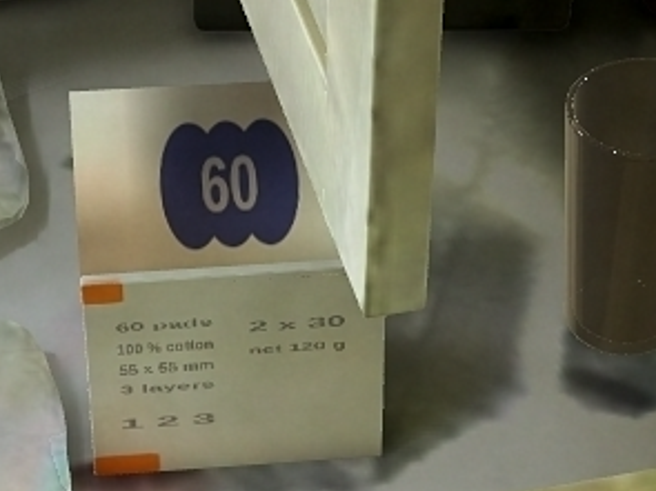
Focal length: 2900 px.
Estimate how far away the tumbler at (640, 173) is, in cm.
135.7
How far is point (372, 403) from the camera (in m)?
1.300
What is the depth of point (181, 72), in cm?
153.2
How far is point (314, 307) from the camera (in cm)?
125.8
